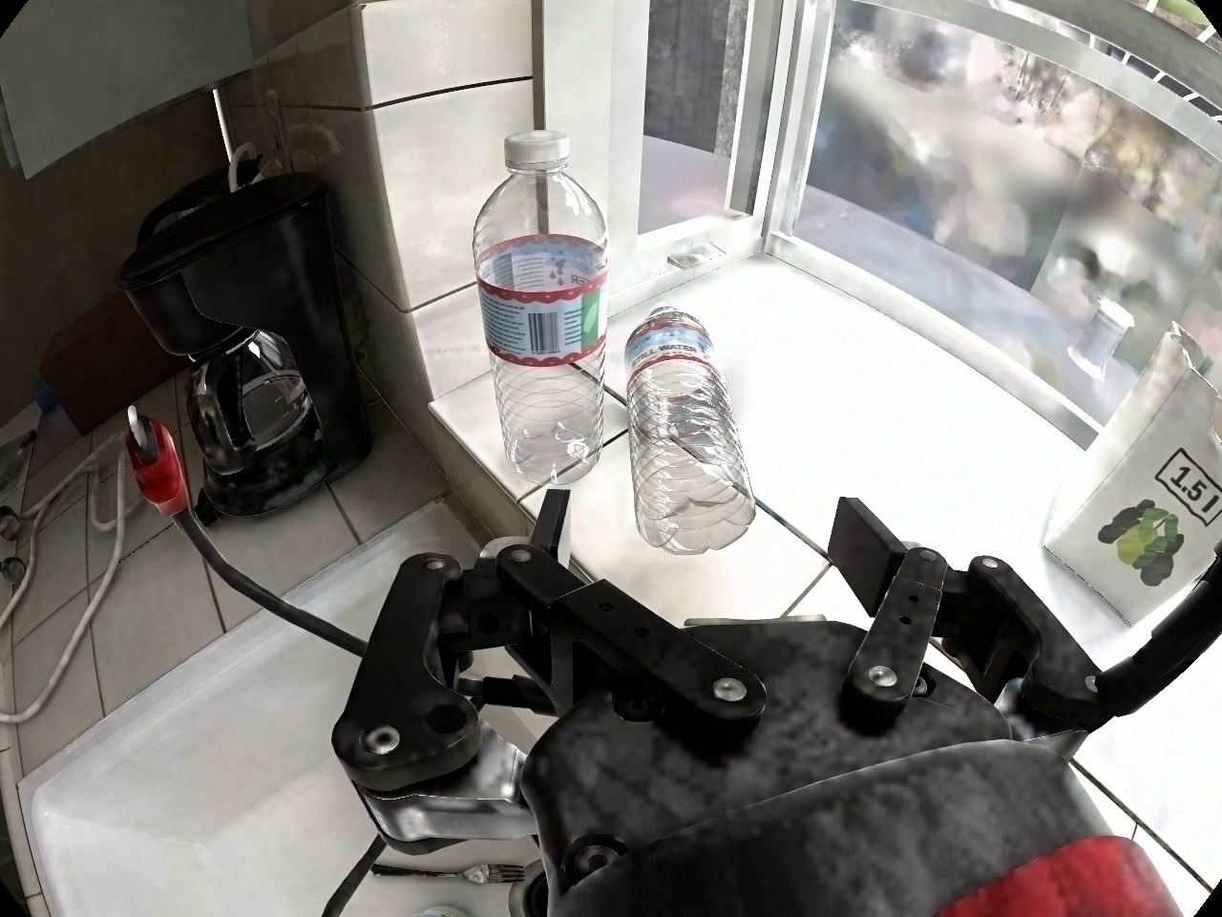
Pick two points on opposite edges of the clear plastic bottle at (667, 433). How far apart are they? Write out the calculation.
Actual size ≈ 6.1 cm
Edges: (629, 443), (734, 418)
Apparent size = √((734 − 629)² + (443 − 418)²) = 108 px
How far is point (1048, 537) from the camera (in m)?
0.274
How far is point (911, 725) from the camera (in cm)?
6.5
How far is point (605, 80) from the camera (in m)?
0.277
